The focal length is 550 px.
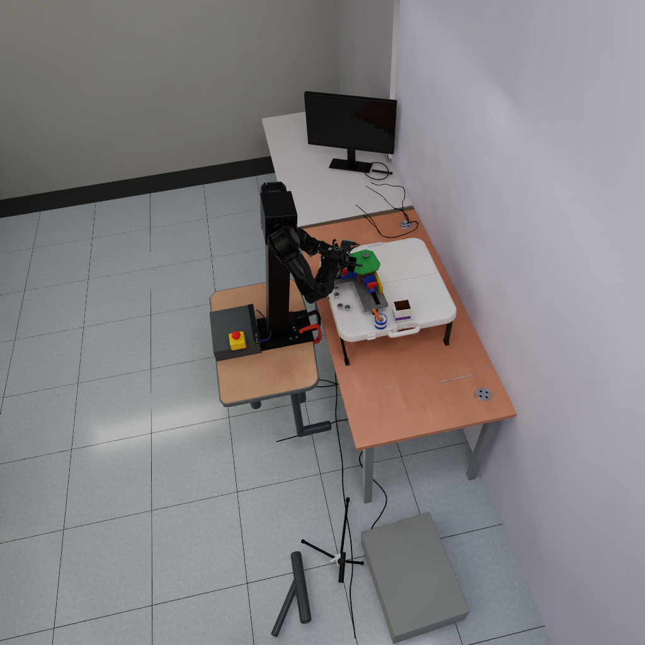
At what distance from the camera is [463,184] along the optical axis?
2.399 meters

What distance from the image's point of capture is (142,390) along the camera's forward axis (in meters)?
3.337

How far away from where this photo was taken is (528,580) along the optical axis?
2.517 metres

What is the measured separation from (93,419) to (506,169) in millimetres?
2609

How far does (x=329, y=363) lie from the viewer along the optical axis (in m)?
3.394

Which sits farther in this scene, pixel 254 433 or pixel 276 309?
pixel 254 433

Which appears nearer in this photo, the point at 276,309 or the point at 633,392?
the point at 633,392

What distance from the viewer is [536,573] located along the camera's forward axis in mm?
2407

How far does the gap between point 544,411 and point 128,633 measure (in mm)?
2066

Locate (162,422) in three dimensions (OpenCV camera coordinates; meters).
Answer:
(-0.928, 0.582, 3.187)

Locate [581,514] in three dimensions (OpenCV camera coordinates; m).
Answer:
(0.901, 0.671, 1.918)

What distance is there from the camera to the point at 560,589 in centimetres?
219.6

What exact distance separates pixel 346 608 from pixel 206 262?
8.212ft

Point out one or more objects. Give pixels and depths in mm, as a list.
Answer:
- screen (335, 130): 3281 mm

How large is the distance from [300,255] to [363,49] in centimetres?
217.0

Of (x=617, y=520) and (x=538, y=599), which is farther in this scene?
(x=538, y=599)

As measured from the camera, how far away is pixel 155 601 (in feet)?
8.448

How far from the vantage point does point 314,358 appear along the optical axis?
2500 mm
